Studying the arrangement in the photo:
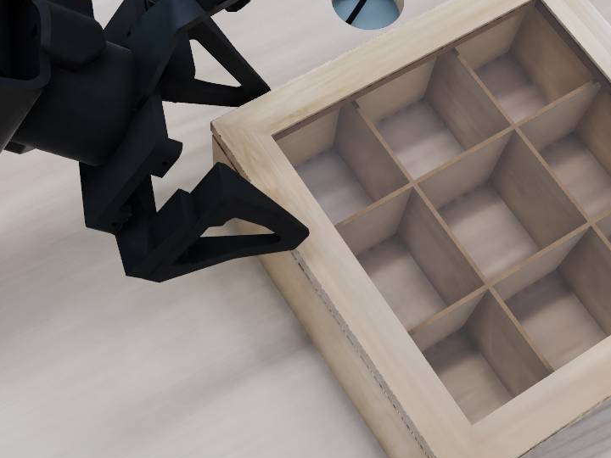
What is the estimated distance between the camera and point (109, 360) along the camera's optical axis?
576 millimetres

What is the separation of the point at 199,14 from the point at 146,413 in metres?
0.24

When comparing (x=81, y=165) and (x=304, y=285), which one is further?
(x=304, y=285)

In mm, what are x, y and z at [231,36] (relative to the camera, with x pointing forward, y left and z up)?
(669, 49, 128)

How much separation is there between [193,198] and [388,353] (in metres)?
0.13

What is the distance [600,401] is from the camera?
495 mm

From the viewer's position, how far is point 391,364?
1.624 ft

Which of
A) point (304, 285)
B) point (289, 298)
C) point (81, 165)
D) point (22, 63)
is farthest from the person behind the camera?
point (289, 298)

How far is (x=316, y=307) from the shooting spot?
1.771ft

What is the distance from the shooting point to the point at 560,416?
49.1cm

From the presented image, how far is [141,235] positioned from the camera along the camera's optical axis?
45.7 cm

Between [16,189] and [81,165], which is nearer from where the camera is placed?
[81,165]

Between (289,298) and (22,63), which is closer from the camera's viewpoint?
(22,63)

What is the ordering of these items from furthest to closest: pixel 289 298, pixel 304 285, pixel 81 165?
pixel 289 298 → pixel 304 285 → pixel 81 165

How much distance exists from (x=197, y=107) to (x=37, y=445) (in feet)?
0.76

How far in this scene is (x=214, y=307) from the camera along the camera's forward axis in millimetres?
593

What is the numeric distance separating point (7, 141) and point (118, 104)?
50mm

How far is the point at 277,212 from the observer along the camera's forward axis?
0.47 meters

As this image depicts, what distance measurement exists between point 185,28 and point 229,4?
0.02 meters

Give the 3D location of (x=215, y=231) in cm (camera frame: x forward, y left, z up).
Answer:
(61.2, 5.4, -0.2)

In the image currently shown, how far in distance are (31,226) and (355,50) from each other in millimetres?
220

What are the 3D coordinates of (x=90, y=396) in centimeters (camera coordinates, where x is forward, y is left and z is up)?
(56.8, 12.1, -9.4)

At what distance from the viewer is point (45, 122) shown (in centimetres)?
43.1
